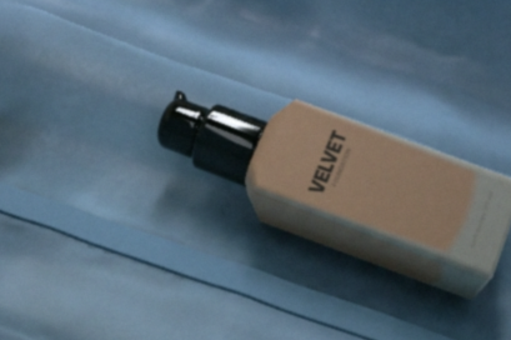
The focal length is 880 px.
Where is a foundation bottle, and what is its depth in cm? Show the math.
Location: (360, 191)
Endpoints: (198, 131), (503, 243)
Apparent span = √((503 - 198)² + (243 - 131)²) = 325 px
Actual span ≈ 8.4 cm
Depth = focal length × actual span / apparent span = 880 × 8.4 / 325 = 22.7 cm
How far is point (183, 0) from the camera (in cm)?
36.0
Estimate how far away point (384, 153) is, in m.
0.227
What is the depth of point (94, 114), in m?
0.268
